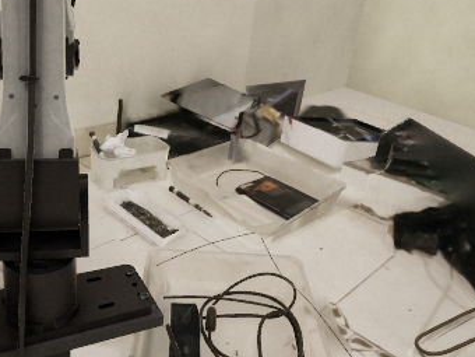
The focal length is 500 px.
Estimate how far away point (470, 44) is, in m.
1.962
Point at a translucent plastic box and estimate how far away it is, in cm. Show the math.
Location: (256, 219)
Endpoints: (176, 157), (314, 219)
Span in pixels = sqrt((314 - 176)**2 + (219 - 157)**2) = 151 px
True span ~ 39.5 cm
Depth = focal length * true span / span in pixels = 500 * 39.5 / 151 = 130.8 cm
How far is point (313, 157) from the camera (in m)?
1.589
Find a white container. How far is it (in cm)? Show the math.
Location: (157, 154)
Endpoints: (91, 169), (167, 154)
Span in pixels = sqrt((167 - 91)**2 + (169 - 154)**2) = 77 px
True span ~ 20.2 cm
Depth = focal length * true span / span in pixels = 500 * 20.2 / 77 = 131.2 cm
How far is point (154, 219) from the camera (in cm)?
114.8
